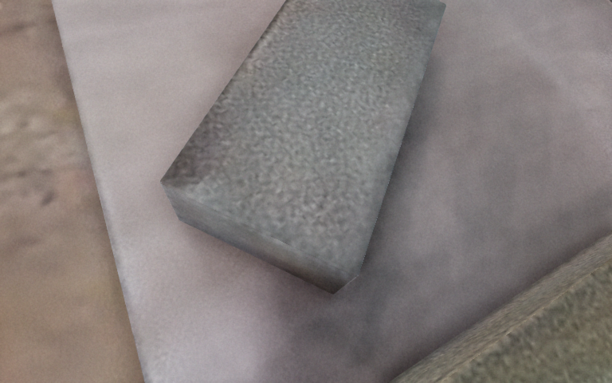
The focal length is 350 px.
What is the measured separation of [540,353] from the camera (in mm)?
82

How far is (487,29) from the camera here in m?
0.175

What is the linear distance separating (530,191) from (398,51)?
0.075m

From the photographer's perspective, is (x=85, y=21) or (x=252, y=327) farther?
(x=85, y=21)

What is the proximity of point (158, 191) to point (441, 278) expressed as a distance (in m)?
0.097

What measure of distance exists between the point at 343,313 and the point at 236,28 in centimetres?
12.2

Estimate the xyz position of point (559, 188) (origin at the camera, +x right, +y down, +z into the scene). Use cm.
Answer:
(10.1, -0.1, 13.9)

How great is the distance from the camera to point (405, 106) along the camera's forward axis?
0.109 metres

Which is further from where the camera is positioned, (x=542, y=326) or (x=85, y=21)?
(x=85, y=21)

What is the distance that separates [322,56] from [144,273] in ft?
0.284

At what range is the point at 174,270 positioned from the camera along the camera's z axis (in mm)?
103

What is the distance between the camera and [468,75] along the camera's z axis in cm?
15.9

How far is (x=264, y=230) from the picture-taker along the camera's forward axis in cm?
8.5

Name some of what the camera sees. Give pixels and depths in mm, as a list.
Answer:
- grey block (333,135): 101 mm

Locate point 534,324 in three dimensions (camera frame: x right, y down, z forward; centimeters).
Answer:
(5.6, 3.2, 8.5)

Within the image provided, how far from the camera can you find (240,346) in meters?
0.097

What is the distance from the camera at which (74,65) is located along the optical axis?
128 mm

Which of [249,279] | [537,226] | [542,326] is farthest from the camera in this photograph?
[537,226]
